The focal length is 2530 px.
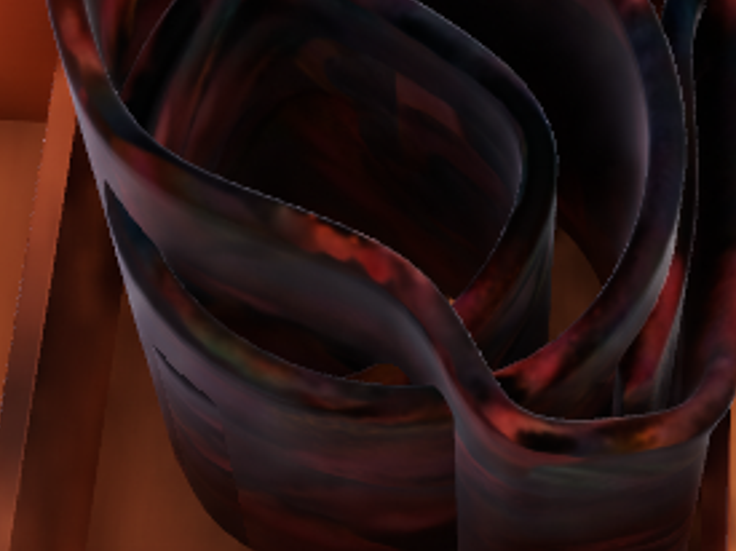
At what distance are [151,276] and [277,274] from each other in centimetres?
1.6

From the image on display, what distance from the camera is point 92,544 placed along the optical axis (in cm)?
33.2

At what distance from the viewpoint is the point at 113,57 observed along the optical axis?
0.309m

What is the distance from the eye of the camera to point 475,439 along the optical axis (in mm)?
273

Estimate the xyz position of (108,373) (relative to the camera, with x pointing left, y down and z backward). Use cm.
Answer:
(3.5, 1.3, -34.2)

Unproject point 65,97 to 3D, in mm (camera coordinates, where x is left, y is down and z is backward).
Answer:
(37, -22, -311)

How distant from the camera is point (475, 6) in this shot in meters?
0.318

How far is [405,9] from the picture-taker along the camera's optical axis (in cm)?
29.2

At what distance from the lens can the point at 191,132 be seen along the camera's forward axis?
30.8 cm

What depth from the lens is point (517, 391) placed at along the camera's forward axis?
27.4 cm

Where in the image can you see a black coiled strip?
[301,124]

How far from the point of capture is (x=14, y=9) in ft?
1.101
